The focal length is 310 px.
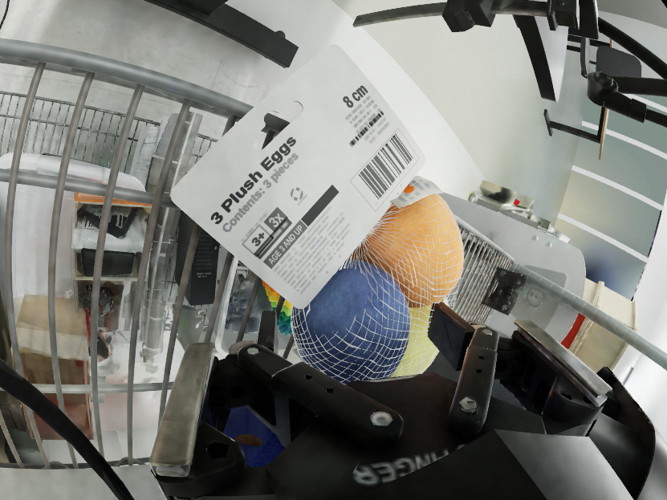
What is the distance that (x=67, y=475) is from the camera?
99 mm

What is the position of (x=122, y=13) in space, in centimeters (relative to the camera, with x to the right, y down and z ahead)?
(-49.2, -59.8, 46.8)

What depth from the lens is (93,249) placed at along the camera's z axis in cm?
35.7

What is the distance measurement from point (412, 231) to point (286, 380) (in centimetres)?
9.1

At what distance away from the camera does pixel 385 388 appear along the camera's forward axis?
92mm

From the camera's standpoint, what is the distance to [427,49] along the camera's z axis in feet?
3.891

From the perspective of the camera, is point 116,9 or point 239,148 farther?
point 116,9

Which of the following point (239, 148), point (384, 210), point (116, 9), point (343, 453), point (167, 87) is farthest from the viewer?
point (116, 9)

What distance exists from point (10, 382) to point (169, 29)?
87.7 cm

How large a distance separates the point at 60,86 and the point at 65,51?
75.3 cm

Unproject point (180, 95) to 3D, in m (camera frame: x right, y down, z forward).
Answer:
(-0.053, -0.057, 0.092)

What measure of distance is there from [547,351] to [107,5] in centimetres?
95.0

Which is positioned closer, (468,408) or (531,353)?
(468,408)

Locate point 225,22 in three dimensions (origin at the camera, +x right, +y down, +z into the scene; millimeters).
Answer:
(-246, -565, 578)

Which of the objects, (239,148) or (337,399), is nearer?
(337,399)

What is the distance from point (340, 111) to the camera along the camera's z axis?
5.00 inches

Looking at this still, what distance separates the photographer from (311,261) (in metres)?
0.132

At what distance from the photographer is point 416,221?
144 mm

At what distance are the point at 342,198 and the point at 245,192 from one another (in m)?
0.043

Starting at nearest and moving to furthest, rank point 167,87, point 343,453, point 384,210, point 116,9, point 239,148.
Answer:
point 343,453, point 167,87, point 239,148, point 384,210, point 116,9

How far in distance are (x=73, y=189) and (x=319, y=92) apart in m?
0.106

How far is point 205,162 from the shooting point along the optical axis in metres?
0.106

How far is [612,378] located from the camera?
33.5 centimetres
